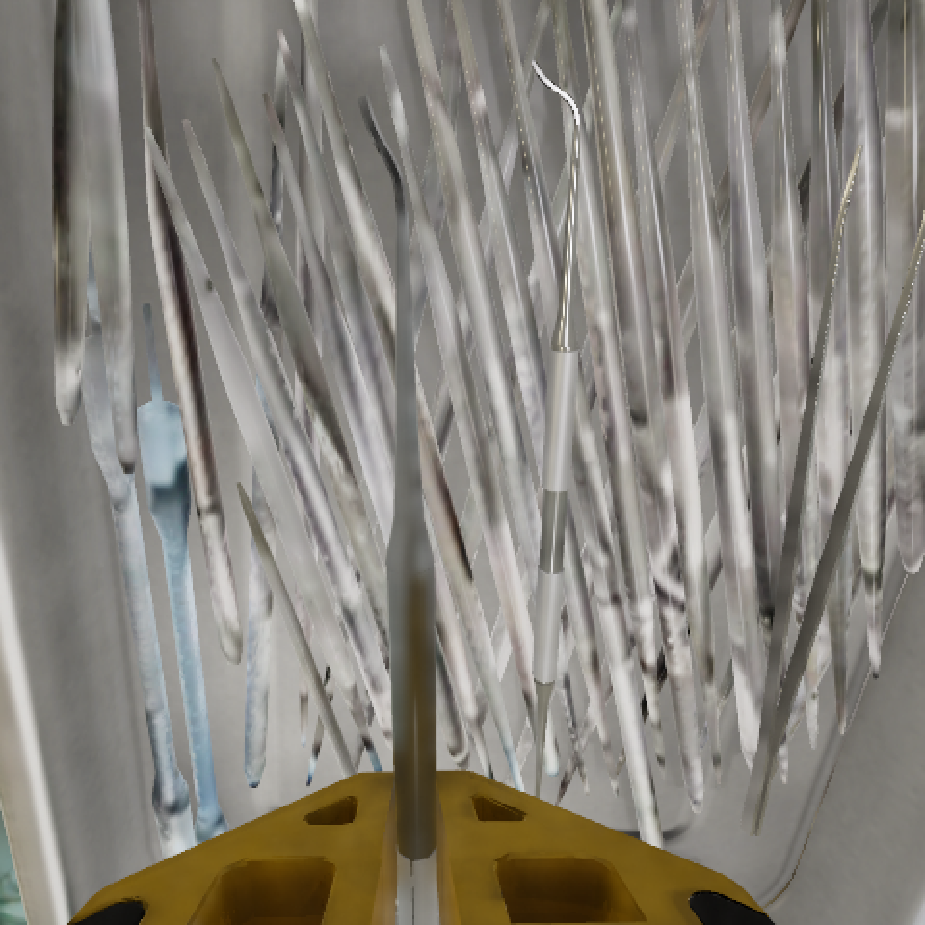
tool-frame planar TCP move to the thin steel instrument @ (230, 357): 34 mm left / 49 mm up
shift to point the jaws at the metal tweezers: 83 mm right / 10 mm up
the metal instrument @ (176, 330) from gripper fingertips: 92 mm
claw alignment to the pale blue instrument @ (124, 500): 60 mm left / 18 mm up
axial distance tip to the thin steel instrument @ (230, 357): 56 mm
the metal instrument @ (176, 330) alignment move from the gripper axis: 45 mm left / 53 mm up
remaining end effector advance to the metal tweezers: 51 mm
